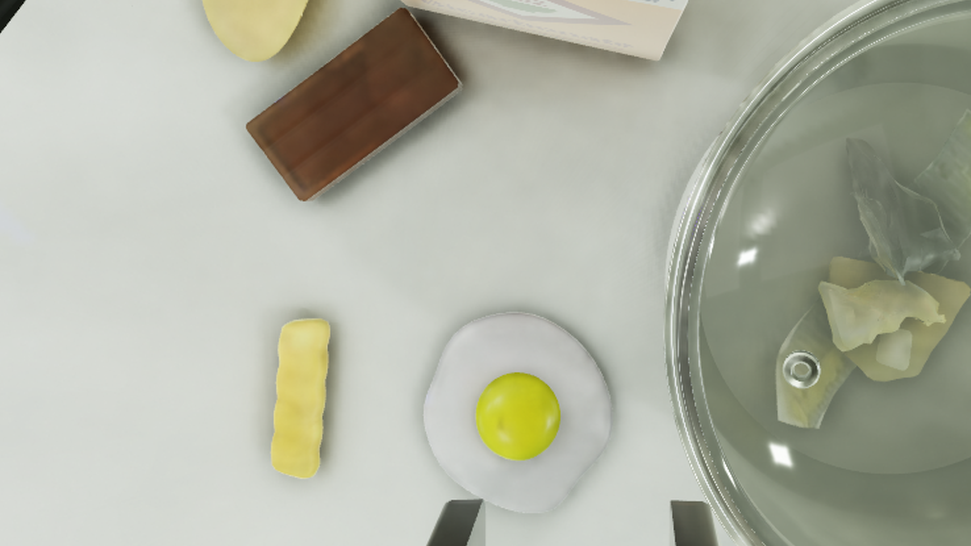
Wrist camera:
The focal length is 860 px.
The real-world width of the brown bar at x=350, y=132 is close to 3.4 centimeters.
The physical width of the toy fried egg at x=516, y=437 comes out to 6.6 centimeters.
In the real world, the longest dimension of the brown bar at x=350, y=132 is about 6.8 centimeters.
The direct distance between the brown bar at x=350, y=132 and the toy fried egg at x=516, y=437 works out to 11.9 centimeters.
